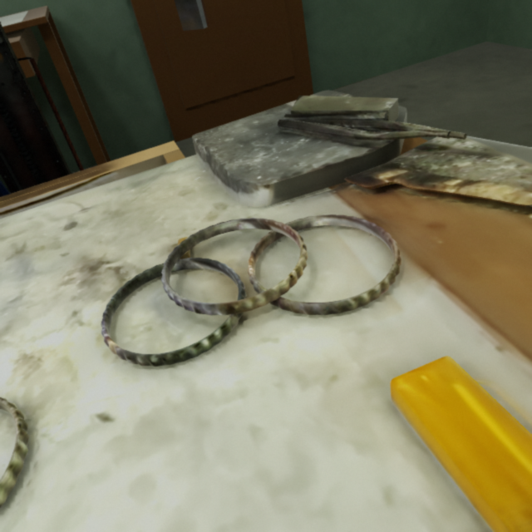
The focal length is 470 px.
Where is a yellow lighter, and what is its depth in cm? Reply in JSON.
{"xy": [489, 444], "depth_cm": 11.9}
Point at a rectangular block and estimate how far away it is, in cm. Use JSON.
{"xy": [324, 106], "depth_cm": 30.3}
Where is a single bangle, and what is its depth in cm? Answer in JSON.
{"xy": [21, 442], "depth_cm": 15.6}
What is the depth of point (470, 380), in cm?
13.6
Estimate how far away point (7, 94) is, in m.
1.036
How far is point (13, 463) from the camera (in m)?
0.149
